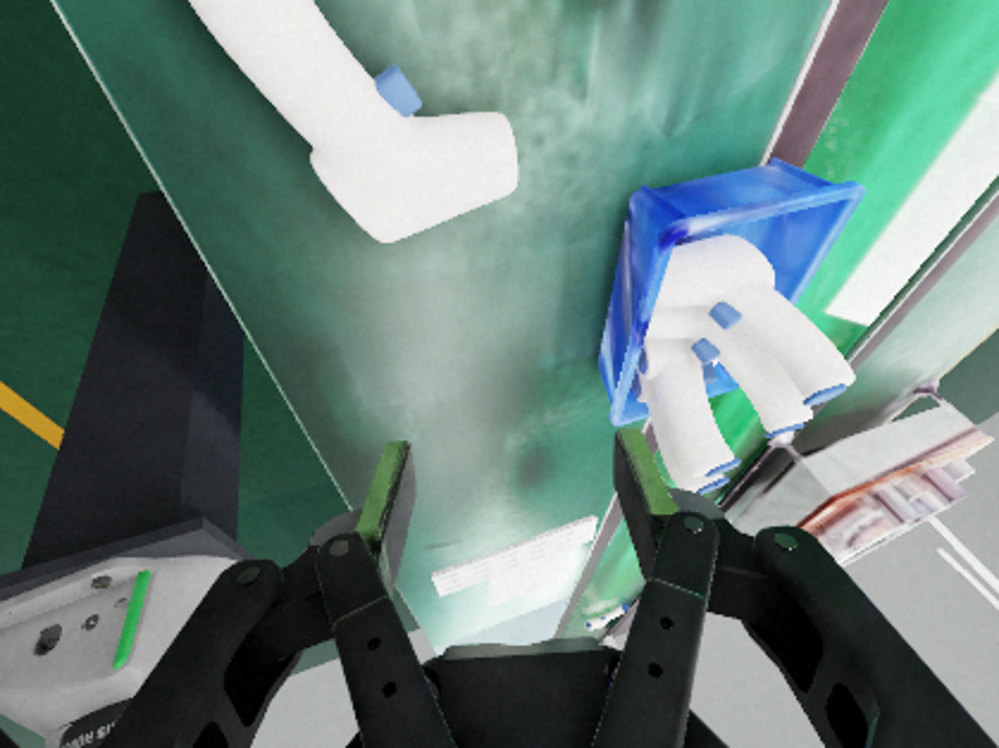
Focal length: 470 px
The thermometer at (x=303, y=58) lies roughly 16.3cm from the fingertips.
The blue plastic bin at (x=726, y=203) lies roughly 21.8cm from the fingertips.
Point (x=830, y=382) lies roughly 23.7cm from the fingertips.
Point (x=654, y=215) lies roughly 18.8cm from the fingertips.
